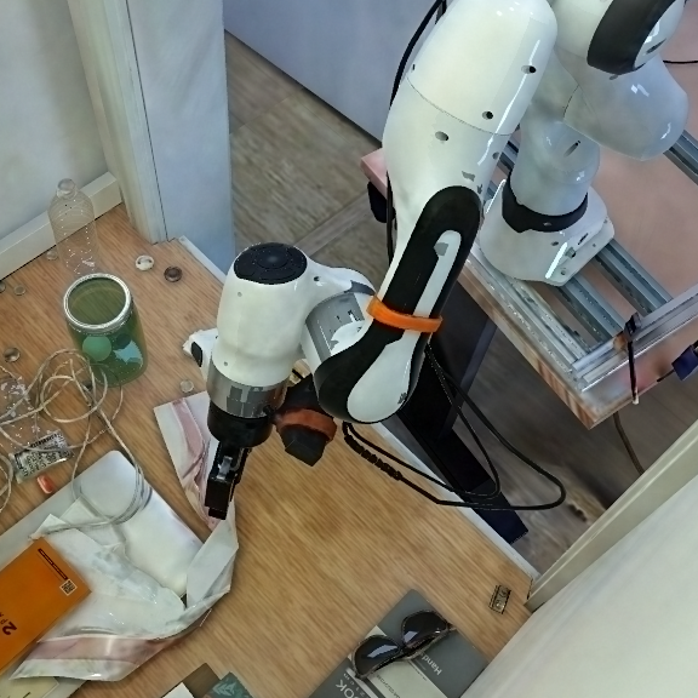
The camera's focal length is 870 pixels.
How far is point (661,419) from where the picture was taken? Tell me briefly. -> Approximately 212.9 cm.
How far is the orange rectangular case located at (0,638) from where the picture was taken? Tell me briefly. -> Approximately 103.1 cm.
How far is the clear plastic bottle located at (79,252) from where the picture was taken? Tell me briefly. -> Approximately 126.5 cm.
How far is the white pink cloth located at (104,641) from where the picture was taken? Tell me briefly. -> Approximately 103.1 cm.
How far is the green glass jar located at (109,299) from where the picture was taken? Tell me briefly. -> Approximately 120.1 cm.
